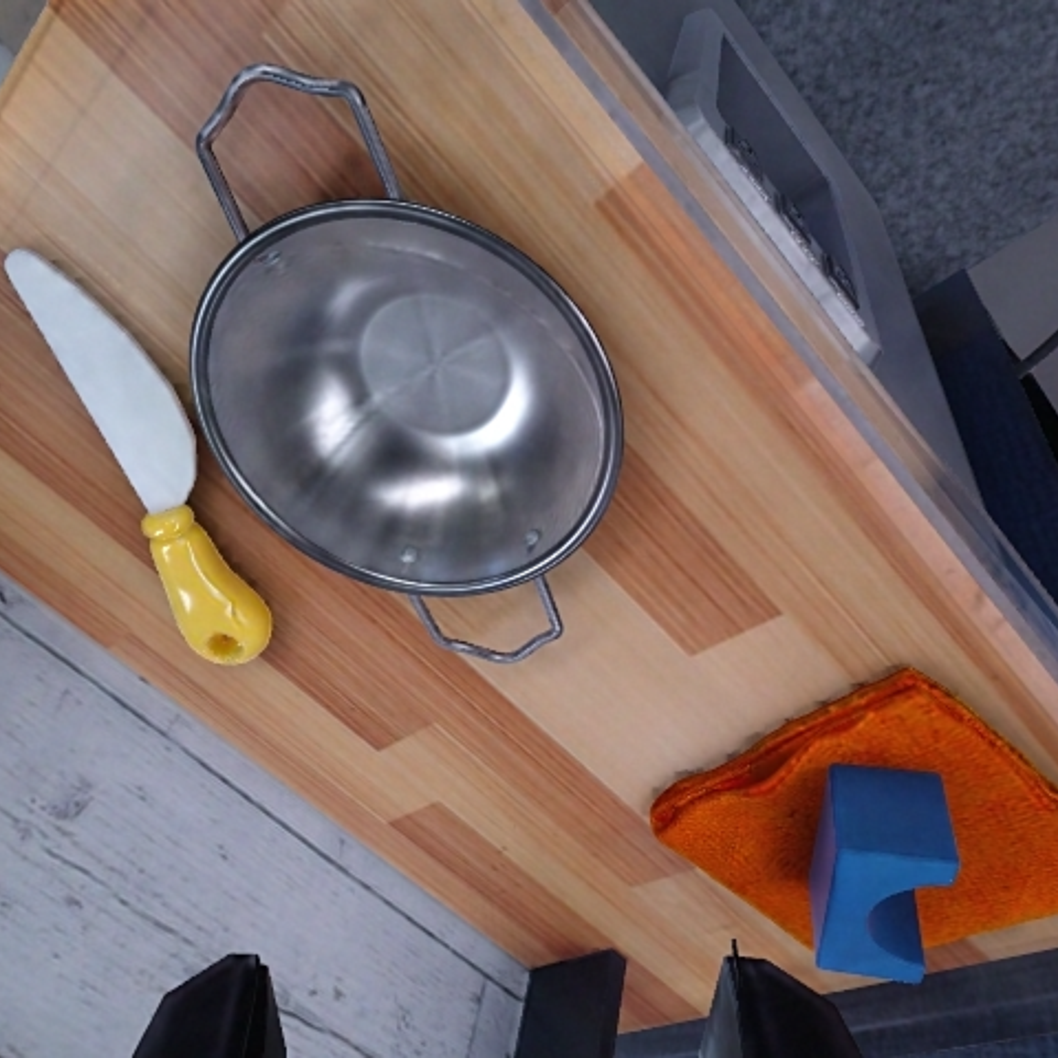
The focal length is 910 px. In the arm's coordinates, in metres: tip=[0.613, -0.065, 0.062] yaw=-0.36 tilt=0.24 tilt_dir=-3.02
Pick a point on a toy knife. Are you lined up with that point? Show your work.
Toy knife: at (221, 618)
Going straight down, the gripper lands at: (603, 492)
Gap right in the picture ~ -0.109 m
Gap up in the picture ~ -0.071 m
Picture right, in the arm's axes = (cos(yaw), sin(yaw)) = (cos(-0.36), sin(-0.36)) = (0.936, -0.352)
Picture up, in the arm's axes = (-sin(yaw), cos(yaw)) = (0.352, 0.936)
Move = gap right * picture right + gap up * picture up = -0.109 * (0.936, -0.352) + (-0.071) * (0.352, 0.936) = (-0.127, -0.028) m
New position = tip + move = (0.613, -0.065) + (-0.127, -0.028) = (0.486, -0.093) m
Distance to move = sqrt((-0.127)**2 + (-0.028)**2) = 0.130 m
Lined up (within 0.02 m)? 0.130 >= 0.02, so no
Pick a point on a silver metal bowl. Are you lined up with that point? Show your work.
Silver metal bowl: at (378, 380)
Going straight down, the gripper lands at: (603, 492)
Gap right in the picture ~ -0.060 m
Gap up in the picture ~ 0.005 m
Picture right, in the arm's axes = (cos(yaw), sin(yaw)) = (cos(-0.36), sin(-0.36)) = (0.936, -0.352)
Picture up, in the arm's axes = (-sin(yaw), cos(yaw)) = (0.352, 0.936)
Move = gap right * picture right + gap up * picture up = -0.060 * (0.936, -0.352) + 0.005 * (0.352, 0.936) = (-0.054, 0.026) m
New position = tip + move = (0.613, -0.065) + (-0.054, 0.026) = (0.559, -0.039) m
Distance to move = sqrt((-0.054)**2 + 0.026**2) = 0.060 m
Lined up (within 0.02 m)? 0.060 >= 0.02, so no
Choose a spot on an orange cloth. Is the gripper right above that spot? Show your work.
Orange cloth: at (1003, 849)
Going straight down, the gripper lands at: (603, 492)
Gap right in the picture ~ 0.124 m
Gap up in the picture ~ -0.122 m
Picture right, in the arm's axes = (cos(yaw), sin(yaw)) = (cos(-0.36), sin(-0.36)) = (0.936, -0.352)
Picture up, in the arm's axes = (-sin(yaw), cos(yaw)) = (0.352, 0.936)
Move = gap right * picture right + gap up * picture up = 0.124 * (0.936, -0.352) + (-0.122) * (0.352, 0.936) = (0.073, -0.158) m
New position = tip + move = (0.613, -0.065) + (0.073, -0.158) = (0.686, -0.223) m
Distance to move = sqrt(0.073**2 + (-0.158)**2) = 0.174 m
Lined up (within 0.02 m)? 0.174 >= 0.02, so no
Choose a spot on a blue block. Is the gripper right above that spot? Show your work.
Blue block: at (873, 849)
Going straight down, the gripper lands at: (603, 492)
Gap right in the picture ~ 0.078 m
Gap up in the picture ~ -0.094 m
Picture right, in the arm's axes = (cos(yaw), sin(yaw)) = (cos(-0.36), sin(-0.36)) = (0.936, -0.352)
Picture up, in the arm's axes = (-sin(yaw), cos(yaw)) = (0.352, 0.936)
Move = gap right * picture right + gap up * picture up = 0.078 * (0.936, -0.352) + (-0.094) * (0.352, 0.936) = (0.040, -0.115) m
New position = tip + move = (0.613, -0.065) + (0.040, -0.115) = (0.653, -0.180) m
Distance to move = sqrt(0.040**2 + (-0.115)**2) = 0.122 m
Lined up (within 0.02 m)? 0.122 >= 0.02, so no
